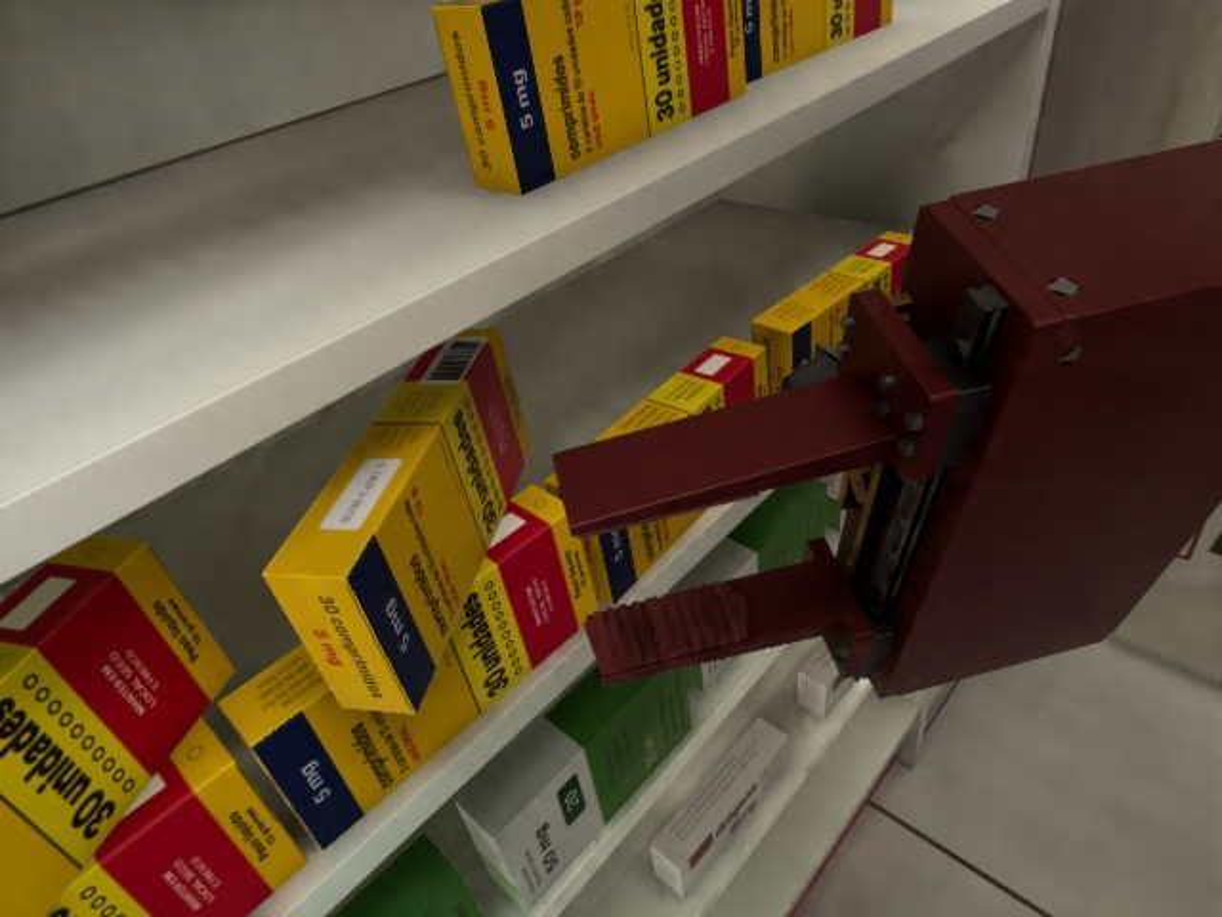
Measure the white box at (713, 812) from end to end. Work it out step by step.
Physical size ≈ 12.4 cm
Edge pixels: (660, 879), (780, 729)
Size in pixels = √((780 - 660)² + (879 - 729)²) = 192 px
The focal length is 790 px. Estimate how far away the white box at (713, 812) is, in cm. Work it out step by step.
Depth = focal length × physical size / size in pixels = 790 × 12.4 / 192 = 51.0 cm
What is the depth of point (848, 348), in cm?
18.7
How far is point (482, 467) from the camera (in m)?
0.254
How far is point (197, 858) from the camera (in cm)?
20.6
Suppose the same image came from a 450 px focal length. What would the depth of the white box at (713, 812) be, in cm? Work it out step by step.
Depth = focal length × physical size / size in pixels = 450 × 12.4 / 192 = 29.1 cm
